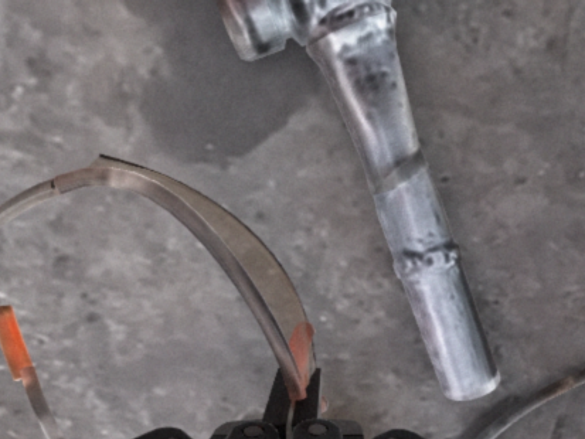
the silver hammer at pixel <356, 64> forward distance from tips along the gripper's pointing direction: 0.074 m
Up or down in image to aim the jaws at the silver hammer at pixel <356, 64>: up
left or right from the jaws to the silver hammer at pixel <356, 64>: right
